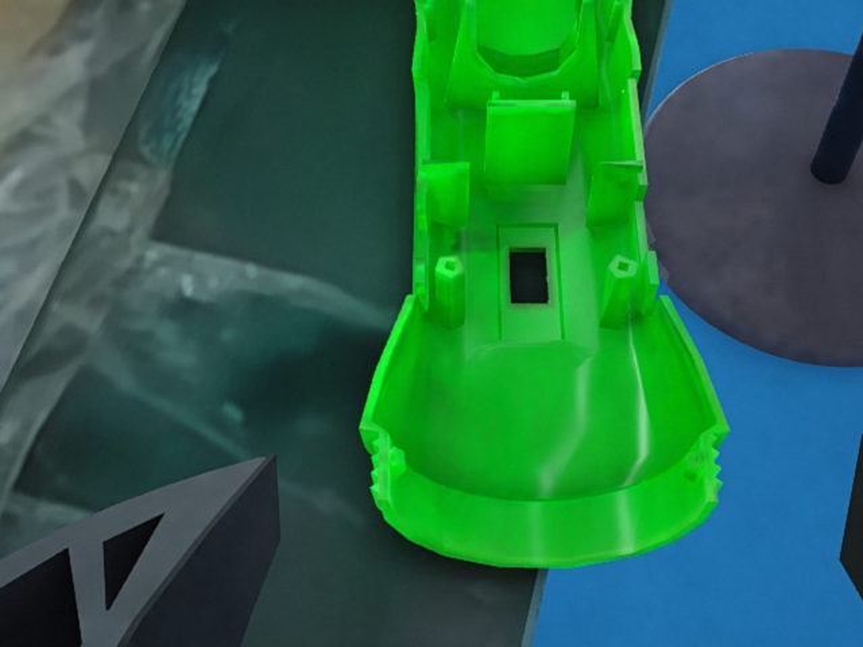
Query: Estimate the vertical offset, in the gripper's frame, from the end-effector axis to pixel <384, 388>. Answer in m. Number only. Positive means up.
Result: -0.02
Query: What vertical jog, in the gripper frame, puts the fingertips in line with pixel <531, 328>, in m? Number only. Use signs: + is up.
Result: -0.02
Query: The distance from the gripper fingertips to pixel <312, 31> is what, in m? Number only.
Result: 0.16
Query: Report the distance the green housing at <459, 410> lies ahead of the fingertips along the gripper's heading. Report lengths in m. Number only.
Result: 0.07
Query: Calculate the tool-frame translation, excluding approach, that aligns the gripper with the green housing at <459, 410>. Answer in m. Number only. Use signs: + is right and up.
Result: -0.01, -0.03
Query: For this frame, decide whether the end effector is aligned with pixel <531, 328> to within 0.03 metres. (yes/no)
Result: Yes.
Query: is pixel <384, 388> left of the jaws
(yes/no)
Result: Yes.
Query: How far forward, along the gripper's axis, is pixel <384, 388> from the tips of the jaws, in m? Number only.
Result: 0.06
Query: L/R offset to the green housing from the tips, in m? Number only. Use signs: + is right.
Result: -0.01
